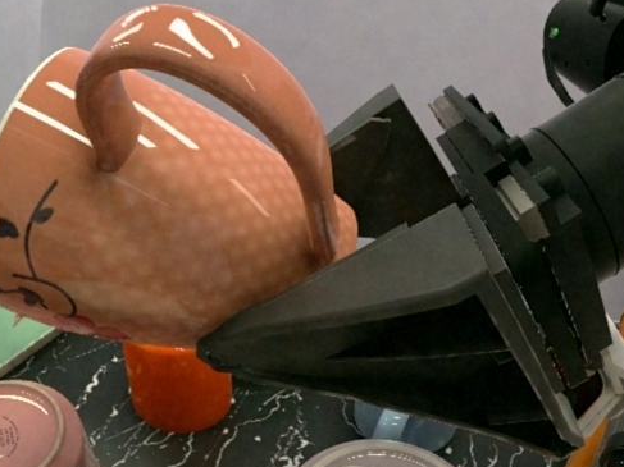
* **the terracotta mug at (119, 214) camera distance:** 8.8cm
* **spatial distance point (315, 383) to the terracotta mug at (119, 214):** 6.7cm
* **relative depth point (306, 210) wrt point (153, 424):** -20.9cm
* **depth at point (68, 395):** 31.7cm
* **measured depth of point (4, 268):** 8.2cm
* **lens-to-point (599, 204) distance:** 9.7cm
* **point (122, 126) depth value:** 8.4cm
